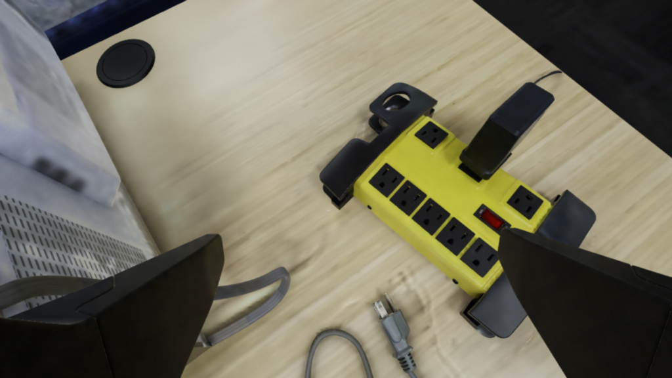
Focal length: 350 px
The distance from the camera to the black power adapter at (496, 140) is 30 centimetres.
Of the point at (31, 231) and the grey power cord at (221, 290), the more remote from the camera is the grey power cord at (221, 290).
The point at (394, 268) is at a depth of 37 centimetres.
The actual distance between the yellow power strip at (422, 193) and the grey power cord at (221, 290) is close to 20 centimetres.
